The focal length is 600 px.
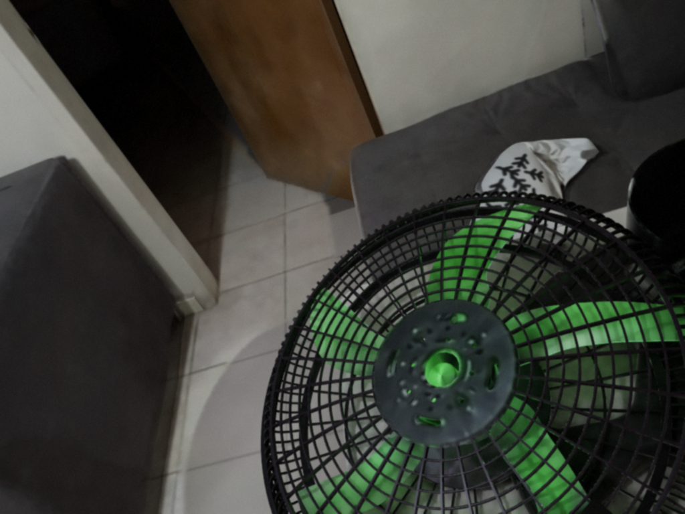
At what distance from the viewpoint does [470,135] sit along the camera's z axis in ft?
5.236

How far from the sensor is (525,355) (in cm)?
62.7

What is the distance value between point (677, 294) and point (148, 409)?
157.4cm

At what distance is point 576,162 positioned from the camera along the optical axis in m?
1.323

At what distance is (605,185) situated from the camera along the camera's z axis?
1.293 m

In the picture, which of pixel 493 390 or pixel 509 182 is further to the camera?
pixel 509 182

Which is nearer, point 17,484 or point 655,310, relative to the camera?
point 655,310

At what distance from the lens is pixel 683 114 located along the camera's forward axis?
136.6cm

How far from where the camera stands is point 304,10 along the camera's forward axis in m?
1.716

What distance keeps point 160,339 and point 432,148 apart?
3.539ft

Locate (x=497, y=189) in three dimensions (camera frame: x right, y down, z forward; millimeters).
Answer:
(343, -149, 1325)

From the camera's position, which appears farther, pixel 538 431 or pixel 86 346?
pixel 86 346

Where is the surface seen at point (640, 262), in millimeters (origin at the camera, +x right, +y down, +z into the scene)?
(285, 5, 571)

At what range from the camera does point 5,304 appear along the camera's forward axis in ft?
4.401

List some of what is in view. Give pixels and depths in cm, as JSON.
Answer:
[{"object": "round fan grille", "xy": [431, 326], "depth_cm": 63.3}]

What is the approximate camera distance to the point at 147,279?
6.606 ft

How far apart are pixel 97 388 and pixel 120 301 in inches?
12.49

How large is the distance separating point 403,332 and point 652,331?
9.55 inches
